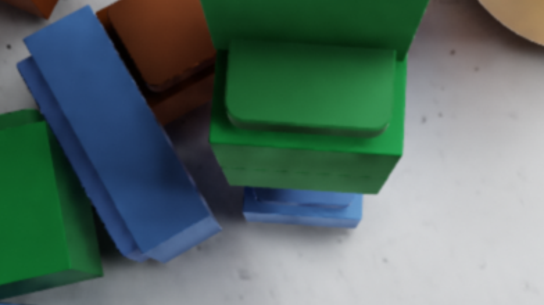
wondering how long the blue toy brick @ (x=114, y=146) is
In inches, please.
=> Around 2.7 inches.
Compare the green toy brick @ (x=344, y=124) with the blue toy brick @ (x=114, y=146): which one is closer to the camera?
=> The green toy brick.
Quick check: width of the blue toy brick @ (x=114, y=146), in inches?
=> Around 1.0 inches.
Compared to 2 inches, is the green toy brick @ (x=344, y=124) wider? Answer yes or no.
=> No.
